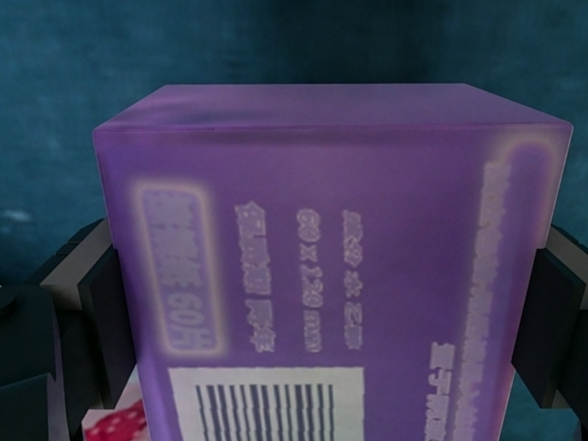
Range to the purple box seen at (325, 211) in m? Leave out the unit. Answer: 0.067
Let me check the distance from the purple box seen at (325, 211) to pixel (161, 439). Use m. Leave out the unit. Answer: 0.055
Which has more distance from the camera: pixel (453, 9) or pixel (321, 351)? Answer: pixel (453, 9)
From where this photo was taken, how far away is pixel (500, 419) in m? Leave out the unit. Answer: 0.084
Give me the range from the camera to pixel (106, 328). Use m. Leave out the unit. Answer: 0.066
What distance separates pixel (221, 397) from the camera in m? Leave out the unit. Answer: 0.082
What distance separates pixel (502, 366) from the camera in m? Leave out the unit. Answer: 0.079
What's the z-distance of pixel (161, 439) from the camera in m? Leave out the unit. Answer: 0.086
